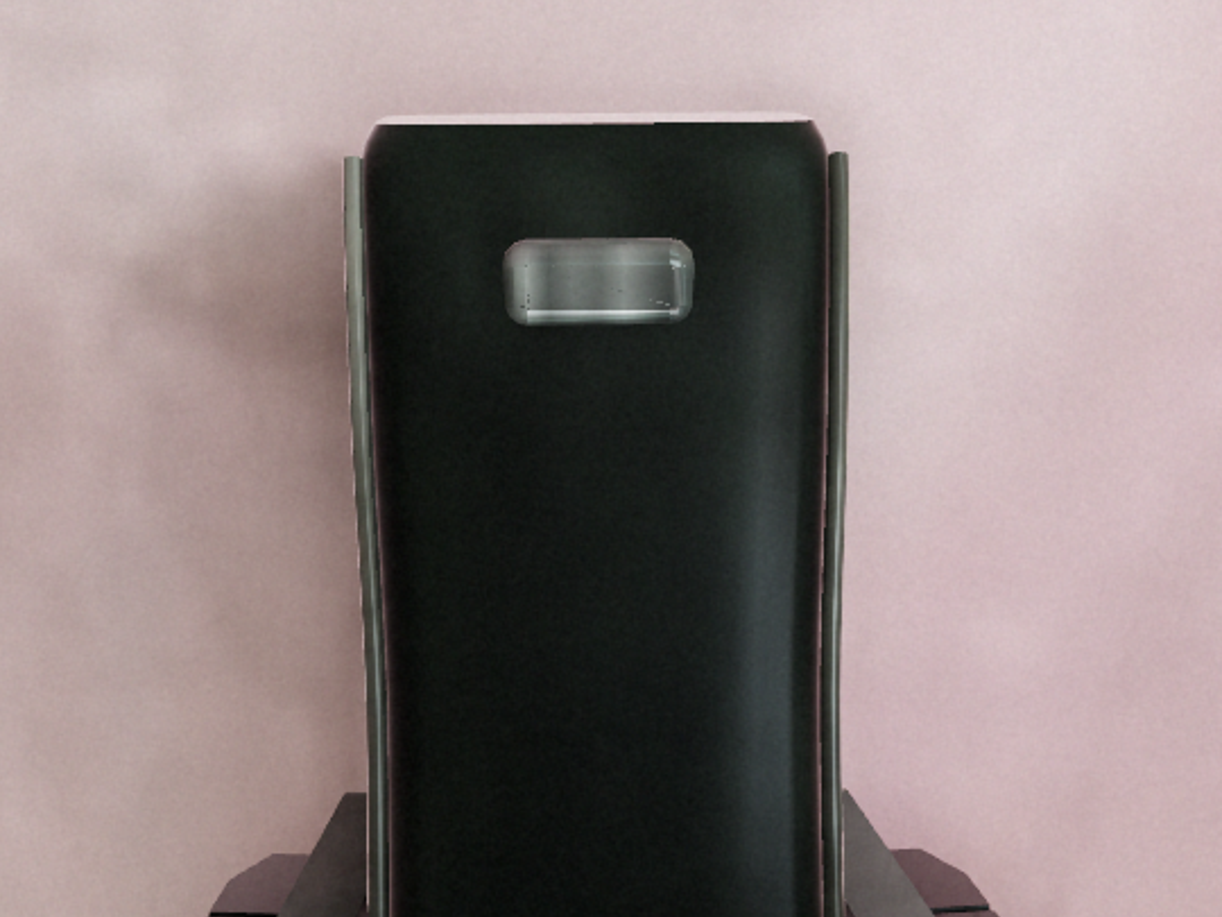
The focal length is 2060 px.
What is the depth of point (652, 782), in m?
0.118
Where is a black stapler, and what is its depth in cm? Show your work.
Position in the image: (664, 621)
Endpoints: (366, 769), (841, 765)
Size in pixels = √((841 - 366)² + (769 - 765)²) = 475 px
Actual size ≈ 2.7 cm
Depth = focal length · actual size / size in pixels = 2060 · 2.7 / 475 = 11.7 cm
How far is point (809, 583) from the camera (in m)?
0.120
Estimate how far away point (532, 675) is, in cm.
11.8
